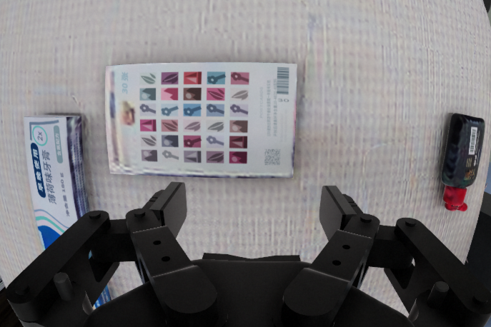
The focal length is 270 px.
Input: What's the distance from my viewpoint to the white box at pixel (256, 136)?
Output: The camera is 0.226 m from the white box at pixel (256, 136).
Input: What's the distance from my viewpoint to the black bottle at pixel (462, 162)?
Output: The camera is 0.228 m from the black bottle at pixel (462, 162).
Input: Any idea how wide the white box at pixel (256, 136) is?
Output: I'd estimate 0.097 m.
